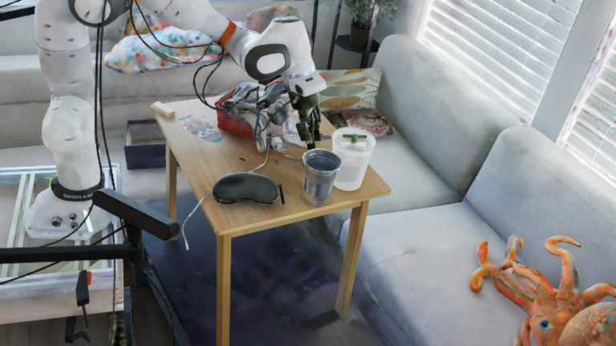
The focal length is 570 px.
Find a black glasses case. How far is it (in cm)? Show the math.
Pixel: (251, 188)
Edges: (212, 187), (282, 189)
Size in pixels = √((282 − 212)² + (189 − 187)²) = 70 px
Actual size ≈ 17.1 cm
Depth = focal length × actual size ÷ size in pixels = 570 × 17.1 ÷ 70 = 139.2 cm
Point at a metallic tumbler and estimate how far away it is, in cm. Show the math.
Pixel: (324, 168)
Edges: (322, 148), (322, 205)
Size in pixels = 205 − 148 = 57 px
Actual size ≈ 14.5 cm
Depth = focal length × actual size ÷ size in pixels = 570 × 14.5 ÷ 57 = 145.0 cm
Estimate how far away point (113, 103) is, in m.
2.648
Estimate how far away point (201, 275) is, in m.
1.926
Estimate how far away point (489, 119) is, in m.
2.346
